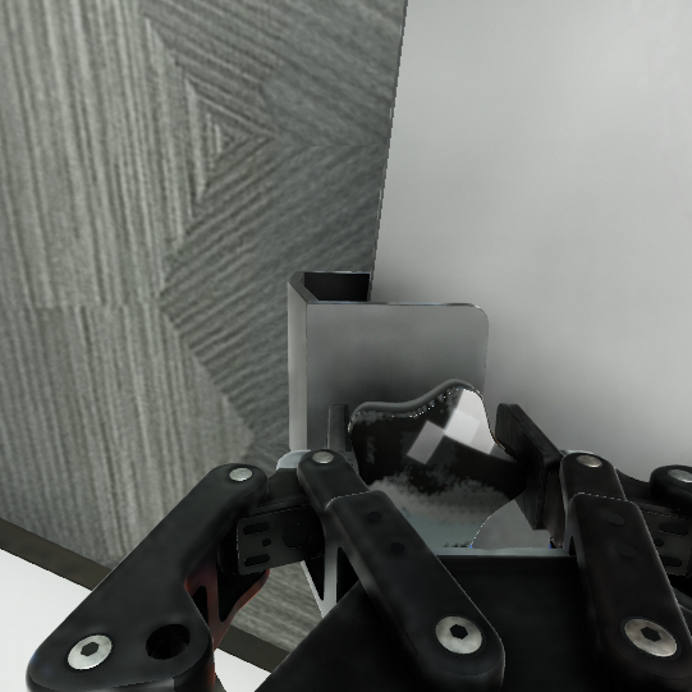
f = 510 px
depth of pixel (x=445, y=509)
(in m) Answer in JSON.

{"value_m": 0.139}

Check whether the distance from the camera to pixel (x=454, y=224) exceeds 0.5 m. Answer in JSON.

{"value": false}

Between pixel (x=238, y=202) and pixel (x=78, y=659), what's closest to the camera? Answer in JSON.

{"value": "pixel (x=78, y=659)"}

